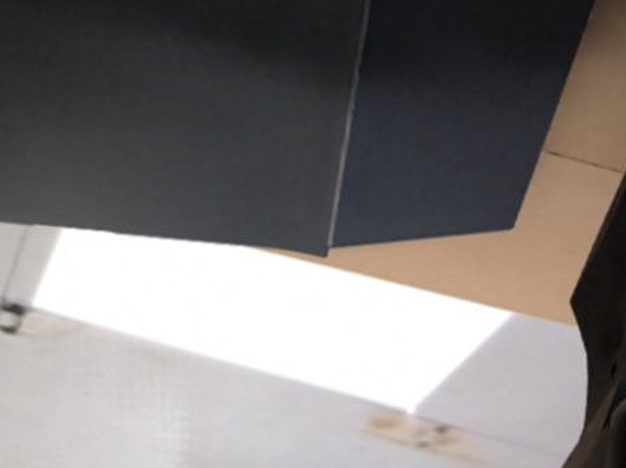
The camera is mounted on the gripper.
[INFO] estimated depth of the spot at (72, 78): 5 inches
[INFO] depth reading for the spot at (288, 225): 6 inches
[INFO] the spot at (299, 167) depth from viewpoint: 6 inches
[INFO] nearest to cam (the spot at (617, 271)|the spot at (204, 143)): the spot at (617, 271)
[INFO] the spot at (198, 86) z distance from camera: 5 inches
